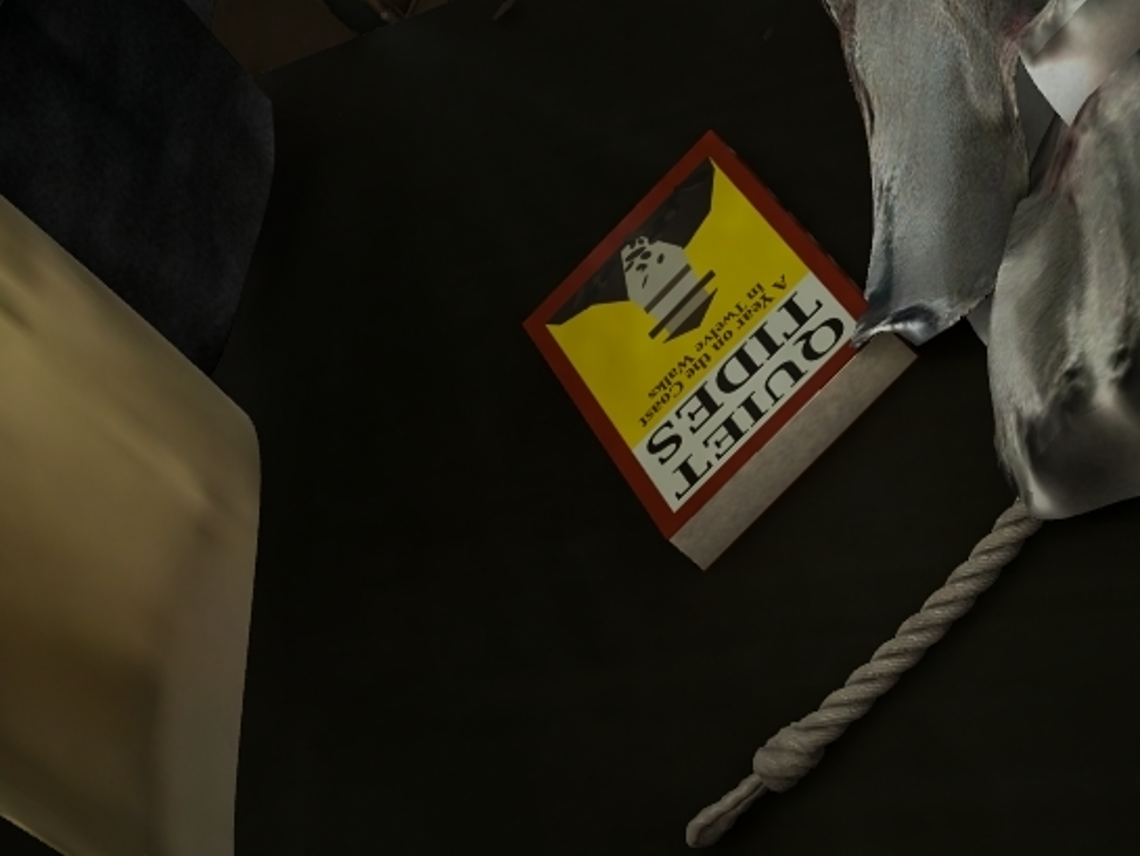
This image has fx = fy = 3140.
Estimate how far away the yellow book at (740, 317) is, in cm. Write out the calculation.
Physical span ≈ 10.7 cm
Endpoints: (607, 451), (817, 241)
Span in the image = √((817 - 607)² + (451 - 241)²) = 297 px
Depth = focal length · physical span / span in the image = 3140 · 10.7 / 297 = 113.1 cm
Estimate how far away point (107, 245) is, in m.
1.361
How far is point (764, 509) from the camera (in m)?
1.086
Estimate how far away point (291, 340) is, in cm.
139.4
